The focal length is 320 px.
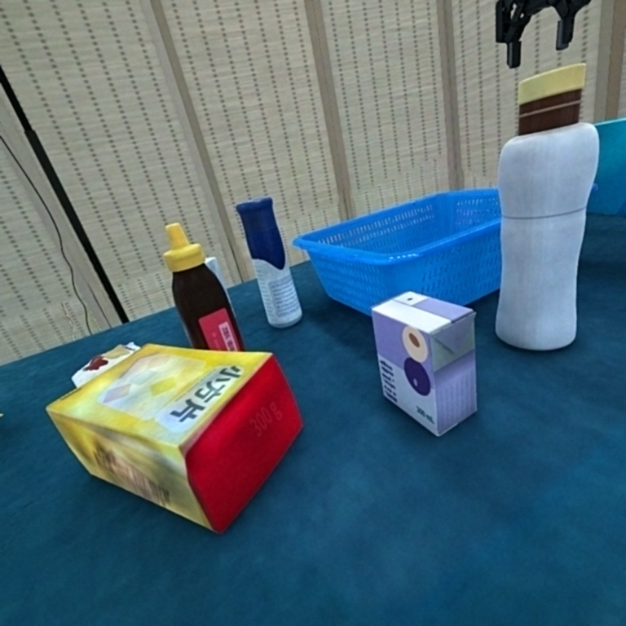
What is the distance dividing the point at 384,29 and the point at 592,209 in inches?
37.17

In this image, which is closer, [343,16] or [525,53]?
[525,53]

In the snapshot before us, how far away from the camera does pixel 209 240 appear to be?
45.65 inches

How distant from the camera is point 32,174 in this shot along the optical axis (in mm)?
919

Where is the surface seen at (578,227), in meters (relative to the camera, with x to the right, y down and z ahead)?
(0.209, -0.068, 0.251)

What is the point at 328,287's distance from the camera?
50.6cm

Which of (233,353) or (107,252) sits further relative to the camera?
(107,252)

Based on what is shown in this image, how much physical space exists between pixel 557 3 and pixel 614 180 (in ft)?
1.028

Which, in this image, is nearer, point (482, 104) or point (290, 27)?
point (290, 27)

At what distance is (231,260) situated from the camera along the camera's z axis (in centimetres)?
120.8

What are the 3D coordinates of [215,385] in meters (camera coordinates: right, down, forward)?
(-0.068, 0.051, 0.222)

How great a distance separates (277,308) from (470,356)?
280 mm

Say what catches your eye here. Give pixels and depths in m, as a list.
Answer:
- white drink bottle [547,159]: 0.232 m
- drink carton [421,340]: 0.209 m
- dark brown squeeze bottle [191,290]: 0.335 m
- blue basket [472,253]: 0.357 m
- light stand [14,103]: 0.704 m

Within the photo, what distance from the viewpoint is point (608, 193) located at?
0.610 metres

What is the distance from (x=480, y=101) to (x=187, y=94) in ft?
3.298

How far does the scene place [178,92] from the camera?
0.996m

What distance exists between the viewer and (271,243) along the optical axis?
41.9cm

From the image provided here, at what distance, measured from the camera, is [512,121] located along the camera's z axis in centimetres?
108.8
